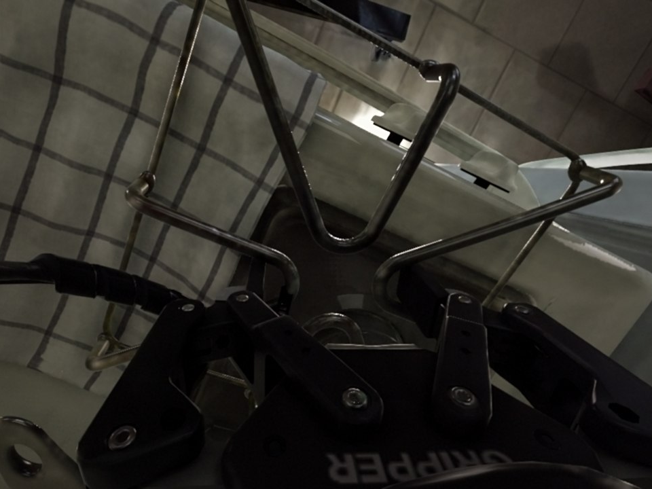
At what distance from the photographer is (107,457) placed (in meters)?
0.057

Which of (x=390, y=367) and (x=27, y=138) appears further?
(x=27, y=138)

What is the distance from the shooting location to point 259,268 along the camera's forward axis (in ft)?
0.463

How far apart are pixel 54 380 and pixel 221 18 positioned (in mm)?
331

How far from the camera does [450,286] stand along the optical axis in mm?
266

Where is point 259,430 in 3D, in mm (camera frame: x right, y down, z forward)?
(-15, 41, 69)

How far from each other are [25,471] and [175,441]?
8.9 centimetres

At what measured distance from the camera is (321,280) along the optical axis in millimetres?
245

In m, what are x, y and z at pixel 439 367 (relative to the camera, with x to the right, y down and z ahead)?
(0.029, 0.032, 0.086)

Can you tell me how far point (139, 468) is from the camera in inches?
2.32

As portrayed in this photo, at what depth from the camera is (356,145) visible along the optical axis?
0.188 m

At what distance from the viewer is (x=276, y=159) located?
17.3 cm

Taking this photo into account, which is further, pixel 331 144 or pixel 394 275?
pixel 394 275

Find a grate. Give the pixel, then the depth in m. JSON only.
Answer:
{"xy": [576, 171], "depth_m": 0.185}

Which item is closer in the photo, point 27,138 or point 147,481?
point 147,481

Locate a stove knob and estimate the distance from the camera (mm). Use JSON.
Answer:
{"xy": [496, 173], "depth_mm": 271}

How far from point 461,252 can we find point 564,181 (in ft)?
0.867

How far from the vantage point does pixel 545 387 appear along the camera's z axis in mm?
112

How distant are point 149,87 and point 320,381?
164mm
